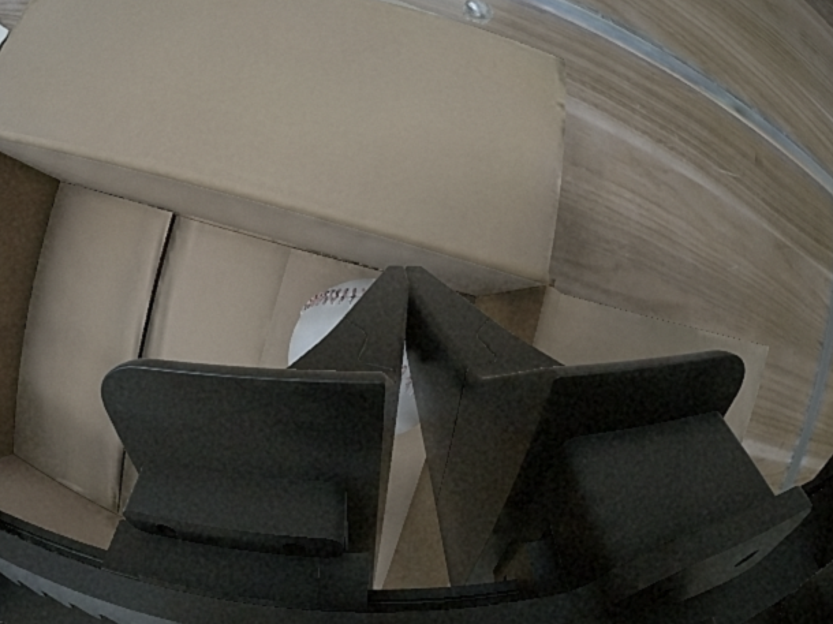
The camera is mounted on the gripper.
(1) In order to align with the spot at (541,82), should the arm translate left or right?
Solution: right
(2) Before grasping the spot at (553,12), should you move the gripper right?
Solution: yep
(3) how far forward along the tool axis is the spot at (541,82) relative to the finger tips
[cm] Number only.
Solution: 7.8
(4) From the tips of the fingers, how far forward along the approach axis is the spot at (553,12) (cm)? Number only.
Solution: 21.4
